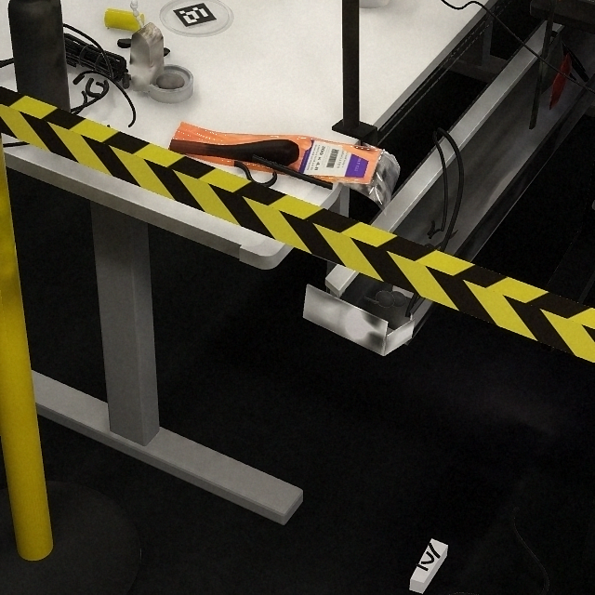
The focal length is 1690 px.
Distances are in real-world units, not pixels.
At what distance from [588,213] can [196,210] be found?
1.05 meters

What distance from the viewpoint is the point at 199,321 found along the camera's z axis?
3.39 metres

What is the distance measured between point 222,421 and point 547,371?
0.64m

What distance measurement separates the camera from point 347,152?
2510 millimetres

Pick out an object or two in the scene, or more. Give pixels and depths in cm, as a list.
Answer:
- black handle (285, 149): 246.9 cm
- clear round disc (187, 24): 277.8 cm

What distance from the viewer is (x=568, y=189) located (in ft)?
12.22

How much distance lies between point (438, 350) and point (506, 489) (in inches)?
14.78

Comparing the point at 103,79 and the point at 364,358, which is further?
the point at 364,358

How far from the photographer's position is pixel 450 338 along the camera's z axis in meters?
3.36

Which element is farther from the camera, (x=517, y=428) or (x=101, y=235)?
(x=517, y=428)

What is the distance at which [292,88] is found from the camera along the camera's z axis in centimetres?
265.1

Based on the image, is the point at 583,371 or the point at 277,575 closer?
the point at 277,575

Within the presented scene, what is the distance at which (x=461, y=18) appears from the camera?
2.81 meters

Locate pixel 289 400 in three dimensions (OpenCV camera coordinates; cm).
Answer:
(-1.5, 19.6, 322.8)

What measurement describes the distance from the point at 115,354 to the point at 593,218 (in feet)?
3.11

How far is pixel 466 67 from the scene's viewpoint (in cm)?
402.5

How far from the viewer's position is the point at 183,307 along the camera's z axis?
3.42 m

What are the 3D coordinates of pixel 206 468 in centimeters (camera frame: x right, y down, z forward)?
(-16.3, 30.7, 304.9)
